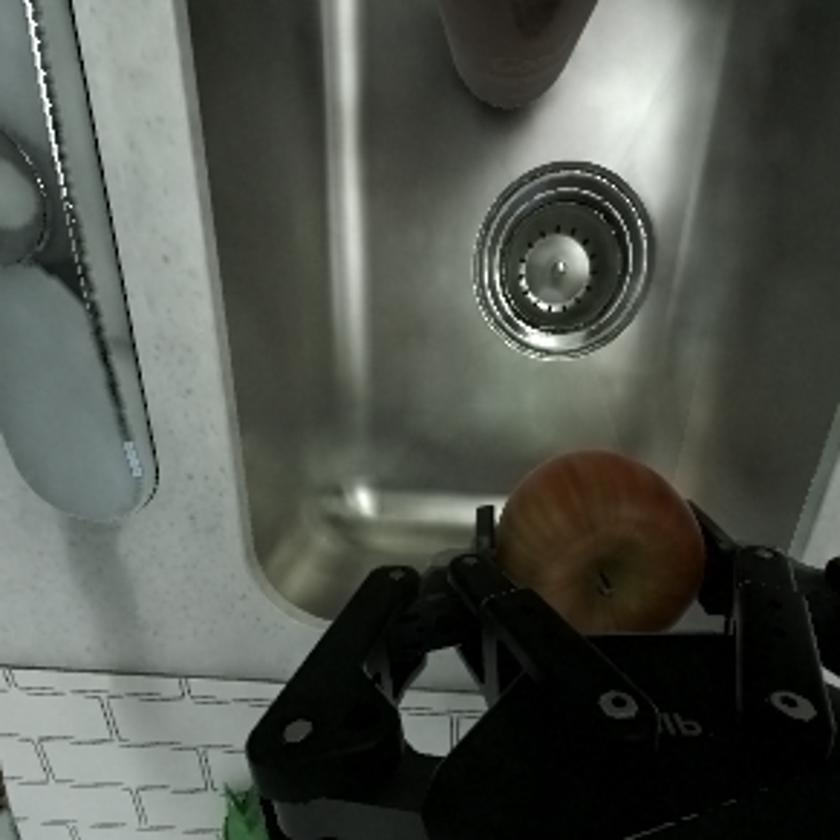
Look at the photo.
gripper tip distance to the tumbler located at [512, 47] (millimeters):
205
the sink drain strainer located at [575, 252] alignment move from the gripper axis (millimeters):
28 to the right, then 109 up
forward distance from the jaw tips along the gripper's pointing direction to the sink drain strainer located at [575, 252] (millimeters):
224
